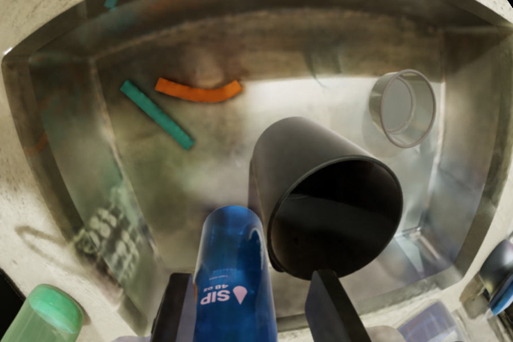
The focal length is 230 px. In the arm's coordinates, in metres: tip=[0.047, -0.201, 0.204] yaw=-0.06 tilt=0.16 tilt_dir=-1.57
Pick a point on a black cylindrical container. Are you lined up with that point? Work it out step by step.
Black cylindrical container: at (304, 173)
Where the gripper would land: (234, 132)
Gap right in the image ≈ 0.034 m
Gap up in the image ≈ 0.019 m, ignoring height (the point only appears below the landing spot because of the viewpoint)
Image right, in the arm's axes = (cos(yaw), sin(yaw)) = (cos(-0.06), sin(-0.06)) = (0.998, -0.060)
Image up, in the arm's axes = (-sin(yaw), cos(yaw)) = (0.060, 0.998)
Move = gap right × image right + gap up × image up = 0.034 × (0.998, -0.060) + 0.019 × (0.060, 0.998) = (0.035, 0.017) m
Target = tip + move = (0.047, -0.201) + (0.035, 0.017) = (0.082, -0.184) m
Length of the move = √(0.035² + 0.017²) = 0.039 m
Lined up (within 0.02 m)? 0.039 ≥ 0.02, so no
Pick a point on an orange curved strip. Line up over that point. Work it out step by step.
Orange curved strip: at (200, 97)
Where the gripper would land: (234, 132)
Gap right in the image ≈ -0.042 m
Gap up in the image ≈ 0.048 m
Image right, in the arm's axes = (cos(yaw), sin(yaw)) = (cos(-0.06), sin(-0.06)) = (0.998, -0.060)
Image up, in the arm's axes = (-sin(yaw), cos(yaw)) = (0.060, 0.998)
Move = gap right × image right + gap up × image up = -0.042 × (0.998, -0.060) + 0.048 × (0.060, 0.998) = (-0.039, 0.050) m
Target = tip + move = (0.047, -0.201) + (-0.039, 0.050) = (0.008, -0.151) m
Length of the move = √((-0.039)² + 0.050²) = 0.063 m
Lined up to begin with (within 0.02 m)? 0.063 ≥ 0.02, so no
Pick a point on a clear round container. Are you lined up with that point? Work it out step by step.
Clear round container: at (398, 119)
Where the gripper would land: (234, 132)
Gap right in the image ≈ 0.244 m
Gap up in the image ≈ 0.038 m
Image right, in the arm's axes = (cos(yaw), sin(yaw)) = (cos(-0.06), sin(-0.06)) = (0.998, -0.060)
Image up, in the arm's axes = (-sin(yaw), cos(yaw)) = (0.060, 0.998)
Move = gap right × image right + gap up × image up = 0.244 × (0.998, -0.060) + 0.038 × (0.060, 0.998) = (0.246, 0.023) m
Target = tip + move = (0.047, -0.201) + (0.246, 0.023) = (0.293, -0.178) m
Length of the move = √(0.246² + 0.023²) = 0.247 m
Lined up (within 0.02 m)? 0.247 ≥ 0.02, so no
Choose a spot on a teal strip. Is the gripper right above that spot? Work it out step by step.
Teal strip: at (131, 94)
Where the gripper would land: (234, 132)
Gap right in the image ≈ -0.131 m
Gap up in the image ≈ 0.058 m
Image right, in the arm's axes = (cos(yaw), sin(yaw)) = (cos(-0.06), sin(-0.06)) = (0.998, -0.060)
Image up, in the arm's axes = (-sin(yaw), cos(yaw)) = (0.060, 0.998)
Move = gap right × image right + gap up × image up = -0.131 × (0.998, -0.060) + 0.058 × (0.060, 0.998) = (-0.127, 0.066) m
Target = tip + move = (0.047, -0.201) + (-0.127, 0.066) = (-0.080, -0.135) m
Length of the move = √((-0.127)² + 0.066²) = 0.143 m
Lined up (within 0.02 m)? 0.143 ≥ 0.02, so no
